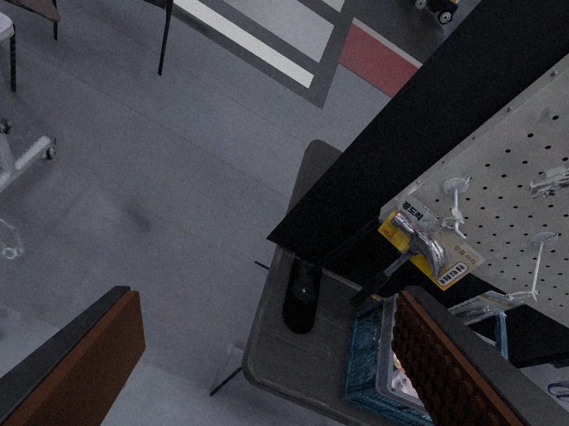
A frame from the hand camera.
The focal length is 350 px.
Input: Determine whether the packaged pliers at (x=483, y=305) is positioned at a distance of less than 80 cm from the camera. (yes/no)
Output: Yes.
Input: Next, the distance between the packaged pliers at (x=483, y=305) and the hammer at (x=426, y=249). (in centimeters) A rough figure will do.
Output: Around 17 cm.
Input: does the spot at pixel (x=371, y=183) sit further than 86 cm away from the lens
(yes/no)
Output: No.
